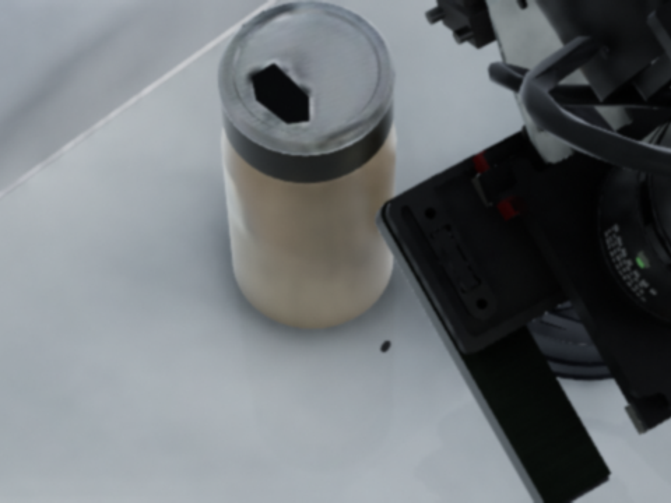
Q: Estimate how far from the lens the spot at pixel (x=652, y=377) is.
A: 27.6 inches, roughly.
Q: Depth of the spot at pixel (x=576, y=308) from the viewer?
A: The camera is 27.9 inches from the spot at pixel (x=576, y=308).
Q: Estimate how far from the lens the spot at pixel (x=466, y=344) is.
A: The spot at pixel (x=466, y=344) sits about 28.0 inches away.
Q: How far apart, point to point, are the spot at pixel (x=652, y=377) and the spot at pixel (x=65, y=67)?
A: Roughly 10.5 inches in a straight line.
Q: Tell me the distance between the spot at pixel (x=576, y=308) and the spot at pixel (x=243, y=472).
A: It comes to 6.9 inches.
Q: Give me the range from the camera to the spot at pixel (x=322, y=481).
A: About 33.1 inches from the camera.
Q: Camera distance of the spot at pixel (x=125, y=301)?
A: About 34.5 inches.
